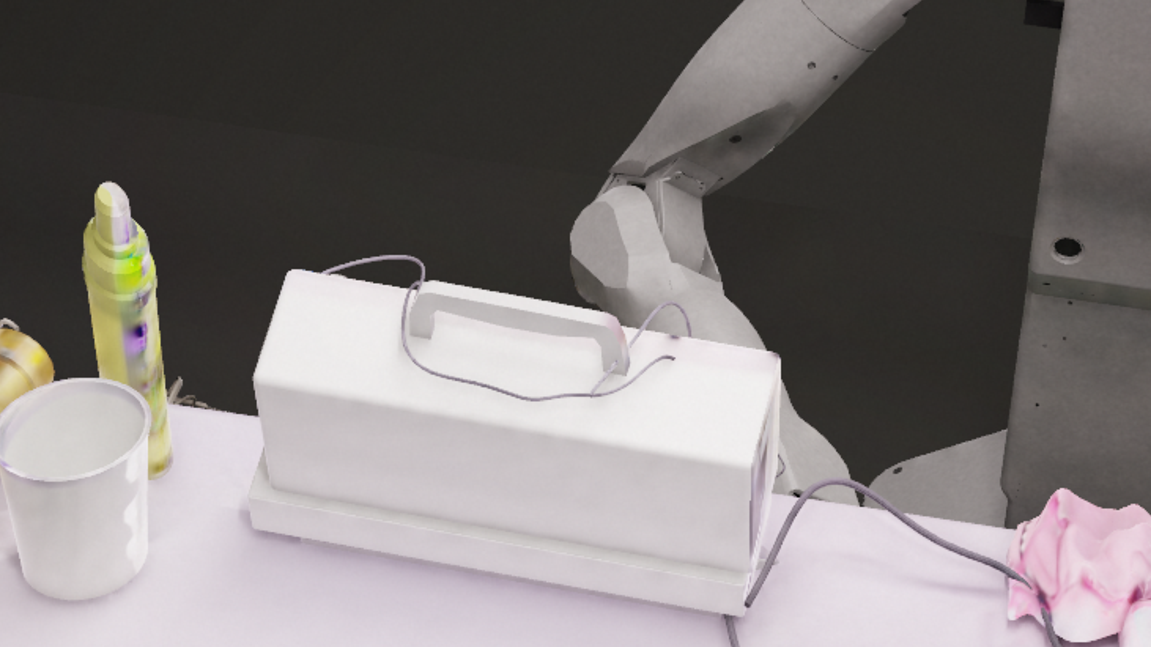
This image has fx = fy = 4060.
Prompt: Tell me the width of the white cylindrical container at (74,523) in the real world. Answer in m.
Response: 0.11

Prompt: How long is the white cylindrical container at (74,523) from one end to the other in m?
Response: 0.17

Prompt: Need depth of the pink cloth at (1140,597) from the camera. Answer in m.
Response: 3.13

